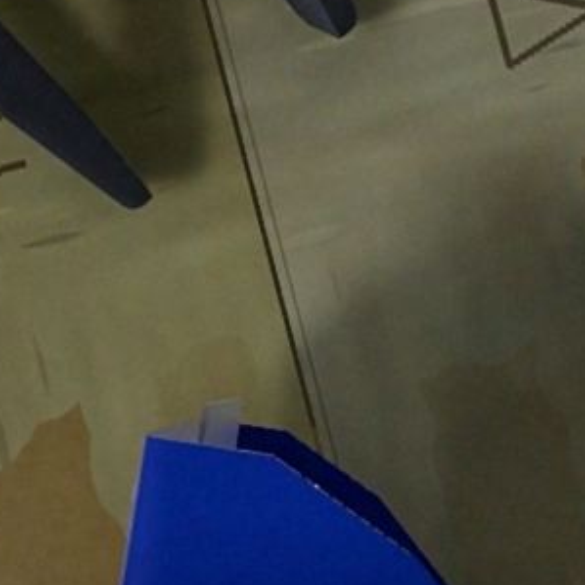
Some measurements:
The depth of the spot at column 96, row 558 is 17.6 cm.
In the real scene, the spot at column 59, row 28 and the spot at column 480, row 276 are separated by 6.5 cm, point to point.
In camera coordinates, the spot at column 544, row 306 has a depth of 17.8 cm.
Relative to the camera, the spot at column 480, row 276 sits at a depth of 17.8 cm.
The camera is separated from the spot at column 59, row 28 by 18.0 cm.
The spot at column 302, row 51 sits 18.0 cm from the camera.
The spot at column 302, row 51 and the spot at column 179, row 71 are 1.7 cm apart.
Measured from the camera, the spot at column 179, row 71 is 18.0 cm away.
